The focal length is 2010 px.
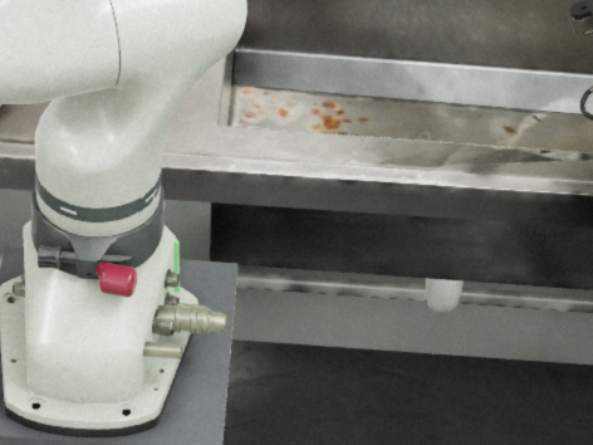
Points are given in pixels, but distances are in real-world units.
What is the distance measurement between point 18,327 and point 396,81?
846 mm

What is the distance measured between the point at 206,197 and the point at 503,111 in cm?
58.6

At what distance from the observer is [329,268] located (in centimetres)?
227.7

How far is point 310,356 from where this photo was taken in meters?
3.082

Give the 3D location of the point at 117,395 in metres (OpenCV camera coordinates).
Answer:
(-0.158, 0.153, 1.791)

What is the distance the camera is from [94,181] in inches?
67.59

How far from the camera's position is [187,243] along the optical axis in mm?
2961

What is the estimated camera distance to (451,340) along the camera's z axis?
3079mm

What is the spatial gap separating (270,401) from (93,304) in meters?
1.263

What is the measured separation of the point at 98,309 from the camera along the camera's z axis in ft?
5.811

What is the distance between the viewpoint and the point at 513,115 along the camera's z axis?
8.351 feet

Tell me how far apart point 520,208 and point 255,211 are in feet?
1.013

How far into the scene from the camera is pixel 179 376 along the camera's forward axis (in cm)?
185.2

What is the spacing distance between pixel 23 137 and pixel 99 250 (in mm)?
384

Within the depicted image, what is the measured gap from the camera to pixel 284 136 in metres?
2.132

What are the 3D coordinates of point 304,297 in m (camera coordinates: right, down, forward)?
(0.012, 0.112, 3.028)

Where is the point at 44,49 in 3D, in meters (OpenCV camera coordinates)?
(-0.201, -0.138, 1.599)
